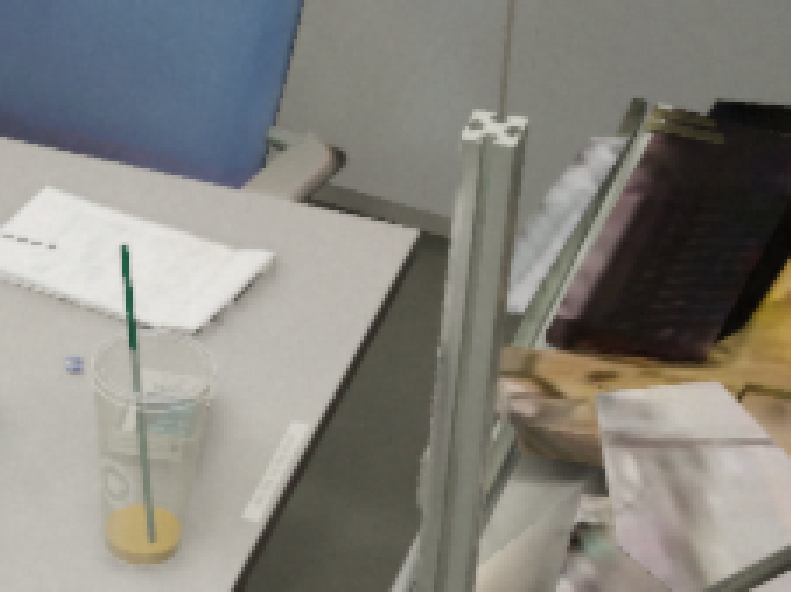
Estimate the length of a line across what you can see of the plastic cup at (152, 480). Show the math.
Real size ≈ 6.9 cm
Opposite edges: (102, 477), (192, 483)
Size in the image = √((192 − 102)² + (483 − 477)²) = 90 px
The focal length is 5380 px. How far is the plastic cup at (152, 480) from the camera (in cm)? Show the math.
Distance from the camera = focal length × real size / size in the image = 5380 × 6.9 / 90 = 412.5 cm
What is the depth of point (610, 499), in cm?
410.1
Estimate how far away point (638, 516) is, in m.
4.080
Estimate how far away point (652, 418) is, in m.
4.178
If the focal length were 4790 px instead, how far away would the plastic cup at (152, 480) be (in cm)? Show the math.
Distance from the camera = focal length × real size / size in the image = 4790 × 6.9 / 90 = 367.2 cm
